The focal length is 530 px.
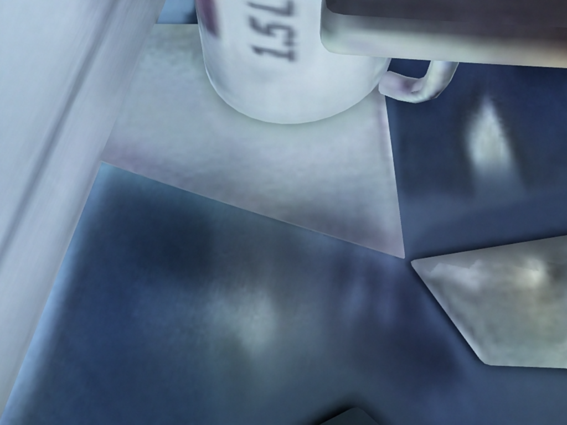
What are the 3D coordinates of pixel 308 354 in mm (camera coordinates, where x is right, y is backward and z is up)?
(12, -243, -66)

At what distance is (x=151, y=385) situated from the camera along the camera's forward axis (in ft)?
0.779

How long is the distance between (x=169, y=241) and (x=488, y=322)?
0.516ft

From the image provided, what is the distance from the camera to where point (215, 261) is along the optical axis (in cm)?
26.2

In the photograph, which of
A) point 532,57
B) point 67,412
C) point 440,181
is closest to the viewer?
point 532,57

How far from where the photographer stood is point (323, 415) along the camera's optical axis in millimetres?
232

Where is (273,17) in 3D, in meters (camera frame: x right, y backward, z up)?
(-0.004, -0.222, 0.082)

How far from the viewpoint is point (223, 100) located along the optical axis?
0.299 m

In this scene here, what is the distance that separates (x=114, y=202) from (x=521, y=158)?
8.62 inches

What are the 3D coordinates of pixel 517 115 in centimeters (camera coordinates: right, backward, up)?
(13.2, -29.6, 5.4)

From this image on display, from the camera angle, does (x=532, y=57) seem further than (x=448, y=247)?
No

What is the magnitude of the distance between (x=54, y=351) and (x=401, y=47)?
20.9cm

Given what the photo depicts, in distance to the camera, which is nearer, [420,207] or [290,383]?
[290,383]

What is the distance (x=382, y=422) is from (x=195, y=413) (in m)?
0.083

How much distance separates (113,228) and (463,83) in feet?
0.695

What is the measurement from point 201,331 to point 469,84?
20.4cm

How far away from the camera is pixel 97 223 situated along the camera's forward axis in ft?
0.887

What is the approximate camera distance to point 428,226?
269mm

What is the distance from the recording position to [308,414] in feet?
0.761

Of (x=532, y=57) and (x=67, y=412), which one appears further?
(x=67, y=412)

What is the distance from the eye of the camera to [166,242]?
0.872 feet

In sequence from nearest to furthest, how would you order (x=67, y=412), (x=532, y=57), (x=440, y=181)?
(x=532, y=57), (x=67, y=412), (x=440, y=181)

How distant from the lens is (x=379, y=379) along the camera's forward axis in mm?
238
